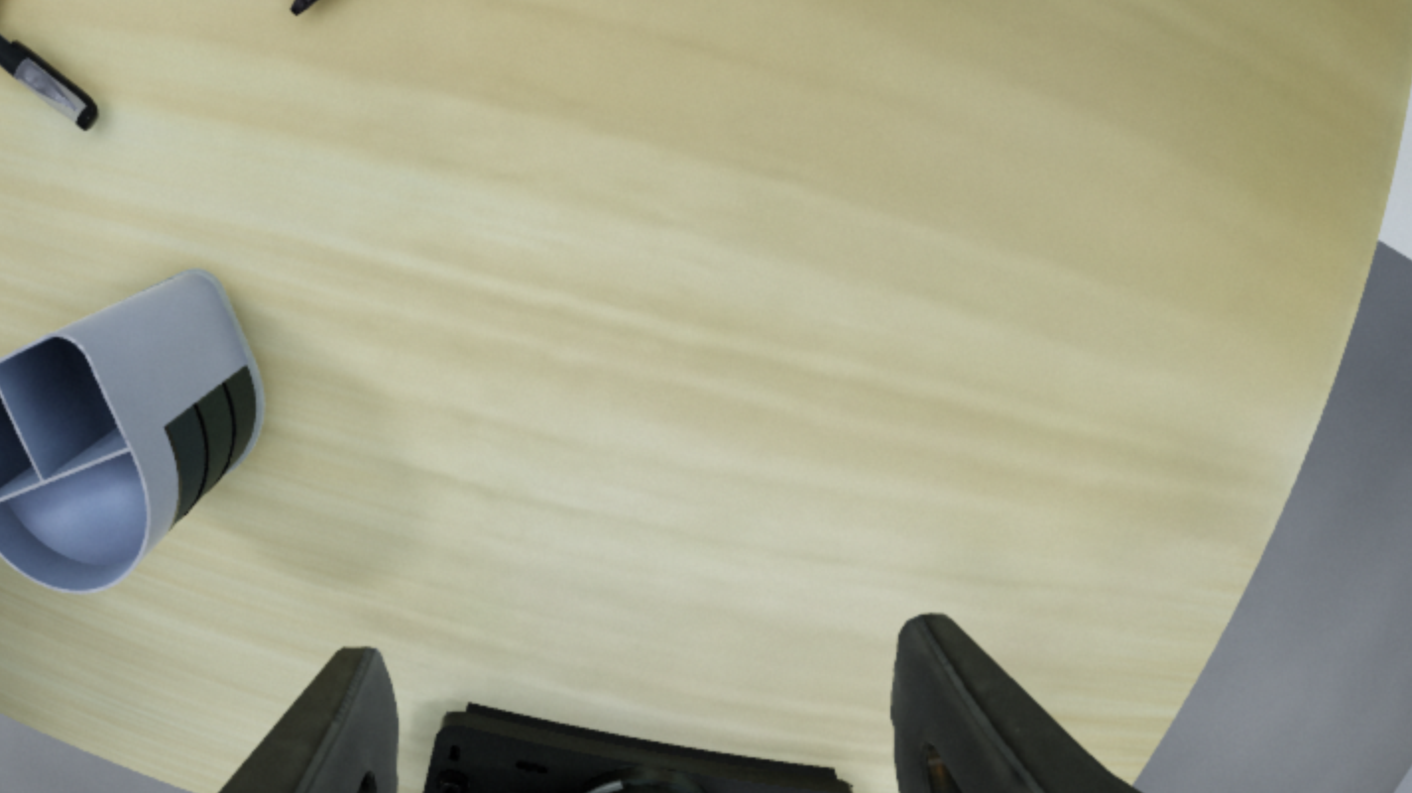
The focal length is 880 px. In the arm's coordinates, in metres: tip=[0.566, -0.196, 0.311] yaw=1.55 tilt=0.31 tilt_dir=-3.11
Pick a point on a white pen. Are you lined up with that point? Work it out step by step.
White pen: pixel (36, 84)
Where the gripper would land: (618, 287)
Gap right in the image ≈ -0.227 m
Gap up in the image ≈ 0.098 m
Image right, in the arm's axes = (cos(yaw), sin(yaw)) = (cos(1.55), sin(1.55)) = (0.021, 1.000)
Image up, in the arm's axes = (-sin(yaw), cos(yaw)) = (-1.000, 0.021)
Move = gap right * image right + gap up * image up = -0.227 * (0.021, 1.000) + 0.098 * (-1.000, 0.021) = (-0.103, -0.225) m
Goal = tip + move = (0.566, -0.196) + (-0.103, -0.225) = (0.463, -0.421) m
Distance to move = sqrt((-0.103)^2 + (-0.225)^2) = 0.247 m
Lined up (within 0.02 m)? 0.247 >= 0.02, so no
